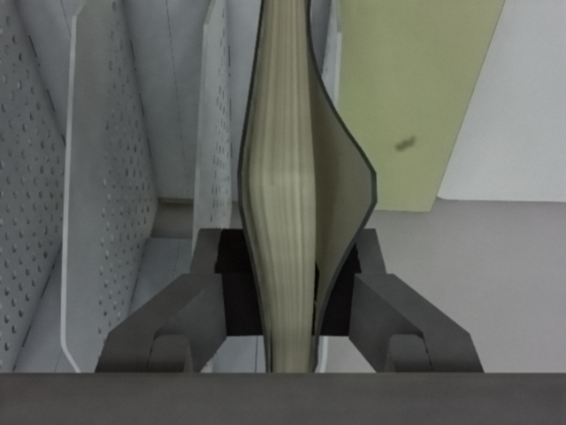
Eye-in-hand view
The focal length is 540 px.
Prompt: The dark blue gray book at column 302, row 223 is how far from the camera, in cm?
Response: approximately 8.8 centimetres

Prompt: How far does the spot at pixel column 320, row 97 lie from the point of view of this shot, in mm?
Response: approximately 100 millimetres

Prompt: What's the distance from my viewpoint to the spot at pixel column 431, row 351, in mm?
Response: approximately 87 millimetres

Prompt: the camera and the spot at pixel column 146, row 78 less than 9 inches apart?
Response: no

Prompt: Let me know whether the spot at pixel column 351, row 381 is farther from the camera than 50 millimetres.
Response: yes

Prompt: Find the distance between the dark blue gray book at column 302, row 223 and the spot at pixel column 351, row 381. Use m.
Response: approximately 0.026 metres

